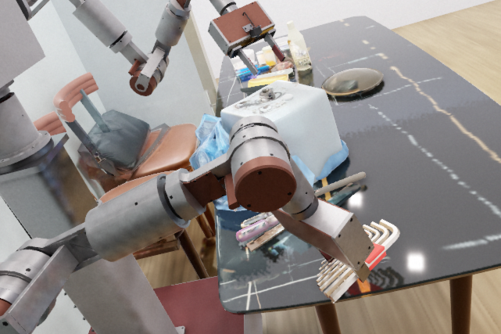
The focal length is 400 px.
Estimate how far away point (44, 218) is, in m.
0.90
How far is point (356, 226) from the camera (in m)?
0.53
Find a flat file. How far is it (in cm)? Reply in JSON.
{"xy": [259, 243], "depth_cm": 83.8}
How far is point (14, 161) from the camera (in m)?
0.82
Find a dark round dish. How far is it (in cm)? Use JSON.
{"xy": [366, 82], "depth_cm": 130.4}
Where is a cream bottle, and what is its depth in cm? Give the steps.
Position in the image: (302, 55)
Edges: (292, 29), (305, 69)
Apparent span = sqrt((305 - 292)^2 + (69 - 29)^2) = 42 px
Physical span: about 16.6 cm
Depth = focal length * physical span / apparent span = 400 * 16.6 / 42 = 158.1 cm
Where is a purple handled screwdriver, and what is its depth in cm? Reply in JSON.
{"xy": [273, 221], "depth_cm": 86.6}
